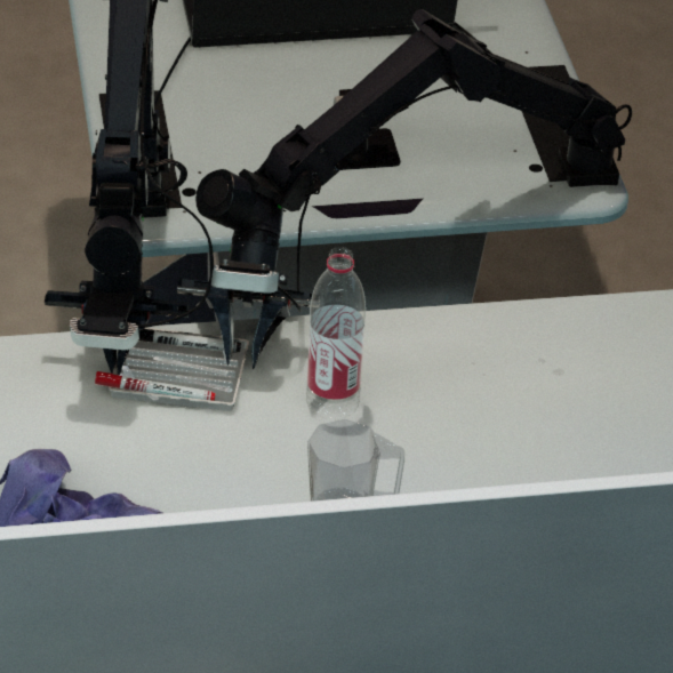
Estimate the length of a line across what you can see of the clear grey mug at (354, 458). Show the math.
Real size ~ 10.6 cm
Edge pixels: (308, 462), (404, 454)
Size in pixels = sqrt((404 - 308)**2 + (462 - 454)**2) = 96 px
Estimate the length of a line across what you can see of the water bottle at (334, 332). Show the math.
Real size ~ 6.1 cm
Edge pixels: (309, 332), (363, 334)
Size in pixels = sqrt((363 - 309)**2 + (334 - 332)**2) = 54 px
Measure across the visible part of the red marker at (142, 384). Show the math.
Real size ~ 14.1 cm
Edge pixels: (96, 377), (214, 397)
Size in pixels = sqrt((214 - 96)**2 + (397 - 377)**2) = 120 px
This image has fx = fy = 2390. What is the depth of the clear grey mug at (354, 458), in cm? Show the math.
Depth = focal length * real size / size in pixels = 2390 * 10.6 / 96 = 263.9 cm
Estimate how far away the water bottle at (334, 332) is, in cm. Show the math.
Depth = focal length * real size / size in pixels = 2390 * 6.1 / 54 = 270.0 cm
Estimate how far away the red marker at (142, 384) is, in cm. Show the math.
Depth = focal length * real size / size in pixels = 2390 * 14.1 / 120 = 280.8 cm
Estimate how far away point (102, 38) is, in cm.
341.4
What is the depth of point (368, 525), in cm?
222.3
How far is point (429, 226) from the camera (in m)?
3.123
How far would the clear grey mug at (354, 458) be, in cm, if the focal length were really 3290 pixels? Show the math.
Depth = focal length * real size / size in pixels = 3290 * 10.6 / 96 = 363.3 cm
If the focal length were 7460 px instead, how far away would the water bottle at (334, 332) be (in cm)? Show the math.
Depth = focal length * real size / size in pixels = 7460 * 6.1 / 54 = 842.7 cm
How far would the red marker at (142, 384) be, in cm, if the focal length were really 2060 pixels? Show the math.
Depth = focal length * real size / size in pixels = 2060 * 14.1 / 120 = 242.1 cm
